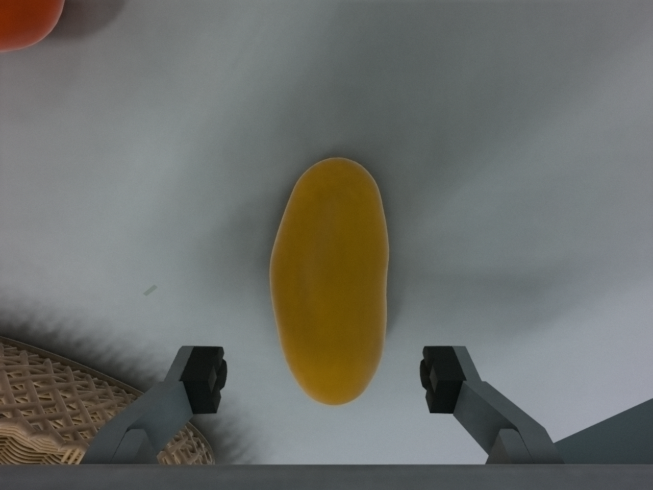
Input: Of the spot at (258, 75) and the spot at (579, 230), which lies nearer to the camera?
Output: It's the spot at (258, 75).
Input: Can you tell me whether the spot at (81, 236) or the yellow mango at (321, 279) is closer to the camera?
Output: That's the yellow mango at (321, 279).
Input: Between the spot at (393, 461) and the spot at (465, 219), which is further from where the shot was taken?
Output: My answer is the spot at (393, 461).
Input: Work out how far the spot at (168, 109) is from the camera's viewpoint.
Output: Its depth is about 14.5 centimetres.
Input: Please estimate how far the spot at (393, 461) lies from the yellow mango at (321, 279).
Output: Roughly 22.7 centimetres in a straight line.
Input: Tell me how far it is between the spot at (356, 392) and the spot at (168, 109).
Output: About 15.6 centimetres, straight-line.
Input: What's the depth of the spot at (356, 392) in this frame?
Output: The camera is 17.3 centimetres from the spot at (356, 392).
